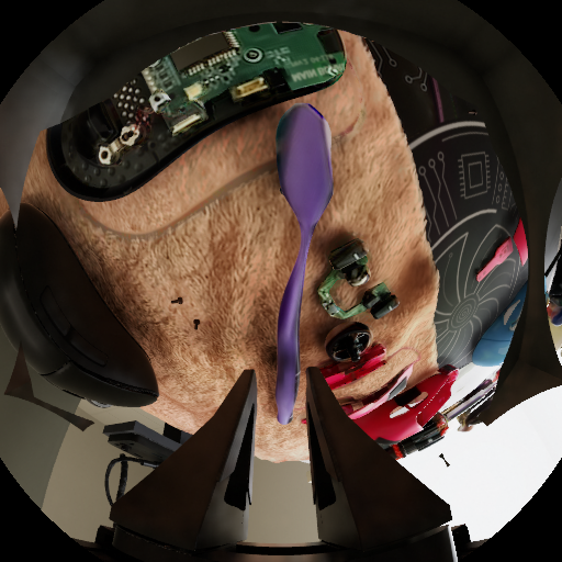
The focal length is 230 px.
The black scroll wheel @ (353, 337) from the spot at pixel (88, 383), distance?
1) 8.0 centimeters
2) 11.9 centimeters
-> 2
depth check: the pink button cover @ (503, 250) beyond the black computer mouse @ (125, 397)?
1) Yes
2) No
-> 1
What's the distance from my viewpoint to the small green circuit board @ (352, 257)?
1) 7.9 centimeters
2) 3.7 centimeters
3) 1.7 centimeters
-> 1
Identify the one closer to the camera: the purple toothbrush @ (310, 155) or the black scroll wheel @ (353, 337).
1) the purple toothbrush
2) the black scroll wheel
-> 1
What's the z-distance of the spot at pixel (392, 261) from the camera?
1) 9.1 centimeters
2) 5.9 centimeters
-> 1
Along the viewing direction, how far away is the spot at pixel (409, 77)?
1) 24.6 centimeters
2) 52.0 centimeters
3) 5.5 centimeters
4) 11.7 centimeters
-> 3
